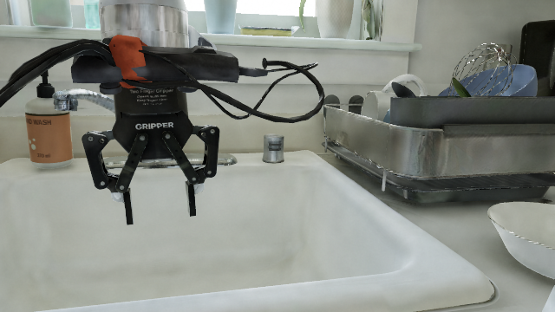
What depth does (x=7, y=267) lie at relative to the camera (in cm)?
55.2

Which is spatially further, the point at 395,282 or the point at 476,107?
the point at 476,107

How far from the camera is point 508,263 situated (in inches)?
14.01

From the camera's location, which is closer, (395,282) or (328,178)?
(395,282)

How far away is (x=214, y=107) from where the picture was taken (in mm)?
799

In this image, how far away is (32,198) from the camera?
597 mm

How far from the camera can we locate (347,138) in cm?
61.7

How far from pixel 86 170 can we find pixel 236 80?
446mm

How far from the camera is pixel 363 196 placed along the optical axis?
1.643 feet

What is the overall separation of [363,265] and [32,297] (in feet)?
1.726

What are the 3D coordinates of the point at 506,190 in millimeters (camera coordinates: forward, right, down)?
(528, 341, 51)

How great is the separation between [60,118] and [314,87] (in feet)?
1.724

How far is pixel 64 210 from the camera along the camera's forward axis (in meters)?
0.616

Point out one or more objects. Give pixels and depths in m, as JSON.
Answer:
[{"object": "metal dish rack", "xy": [362, 147], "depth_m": 0.556}, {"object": "faucet spout", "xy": [69, 100], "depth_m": 0.422}, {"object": "chrome air gap cap", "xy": [272, 157], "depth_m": 0.702}, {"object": "soap pump bottle", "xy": [42, 122], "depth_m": 0.602}]

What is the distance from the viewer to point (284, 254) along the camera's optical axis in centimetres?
71.3

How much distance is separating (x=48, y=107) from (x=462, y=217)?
670 millimetres

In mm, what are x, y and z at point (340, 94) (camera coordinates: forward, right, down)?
(855, 152, -150)

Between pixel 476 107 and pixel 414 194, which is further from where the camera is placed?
pixel 414 194
